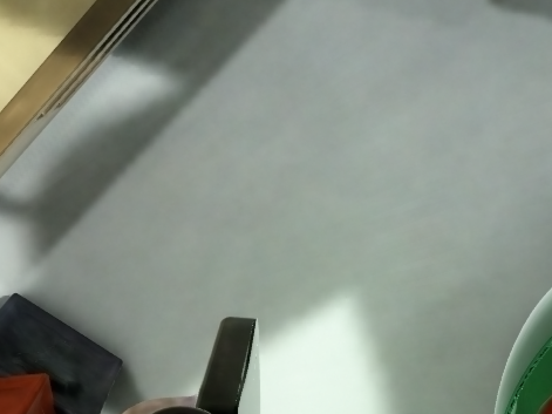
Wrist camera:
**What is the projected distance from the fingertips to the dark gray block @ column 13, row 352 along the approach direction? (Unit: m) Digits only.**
0.125

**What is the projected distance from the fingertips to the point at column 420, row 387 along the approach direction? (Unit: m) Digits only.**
0.165

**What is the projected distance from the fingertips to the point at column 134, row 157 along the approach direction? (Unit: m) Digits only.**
0.165

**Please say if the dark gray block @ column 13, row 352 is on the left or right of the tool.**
left

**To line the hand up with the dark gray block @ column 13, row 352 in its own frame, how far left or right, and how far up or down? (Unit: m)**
left by 0.149, then down by 0.069

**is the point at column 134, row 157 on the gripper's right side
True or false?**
false

